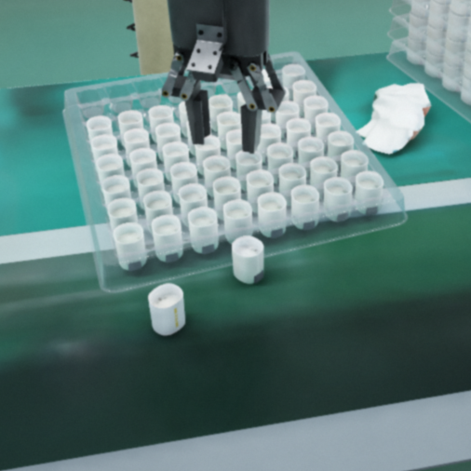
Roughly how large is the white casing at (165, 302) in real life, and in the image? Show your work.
True span: about 4.5 cm
Edges: (164, 284), (169, 335)
Span in pixels = sqrt((169 - 164)^2 + (335 - 284)^2) = 51 px
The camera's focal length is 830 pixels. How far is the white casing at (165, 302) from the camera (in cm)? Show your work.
Distance = focal length * true span / span in pixels = 830 * 4.5 / 51 = 73.2 cm
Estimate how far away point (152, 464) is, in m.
0.629
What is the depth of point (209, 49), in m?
0.762
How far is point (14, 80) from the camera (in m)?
2.539
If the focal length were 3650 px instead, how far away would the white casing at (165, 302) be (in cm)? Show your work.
Distance = focal length * true span / span in pixels = 3650 * 4.5 / 51 = 322.1 cm
